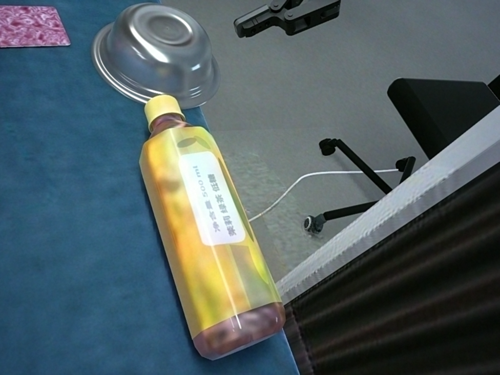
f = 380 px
From the pink playing card located at (19, 33) to the yellow drink bottle located at (206, 268) it is 0.29 m.
In this photo, of the yellow drink bottle located at (206, 268) and the pink playing card located at (19, 33), the one closer to the camera is the yellow drink bottle.
Edge to edge, the yellow drink bottle located at (206, 268) spans 0.06 m.
Relative to the camera, the silver metal bowl located at (141, 58) sits at a depth of 0.35 m.
